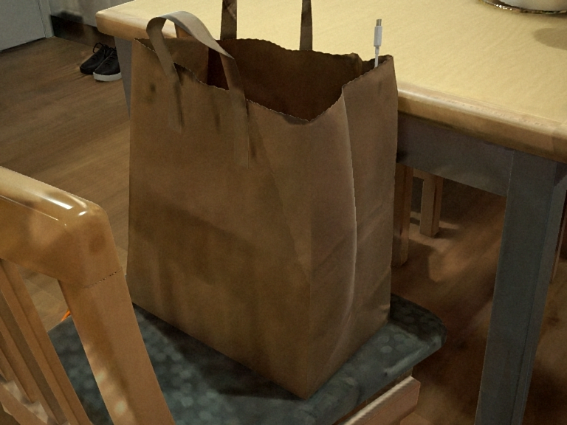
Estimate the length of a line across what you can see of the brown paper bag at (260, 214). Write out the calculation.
Actual size ≈ 38.7 cm
Edge pixels: (257, 373), (265, 39)
Apparent size = sqrt((265 - 257)^2 + (373 - 39)^2) = 334 px
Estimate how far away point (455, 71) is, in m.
0.877
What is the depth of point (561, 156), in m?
0.740
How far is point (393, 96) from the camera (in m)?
0.764
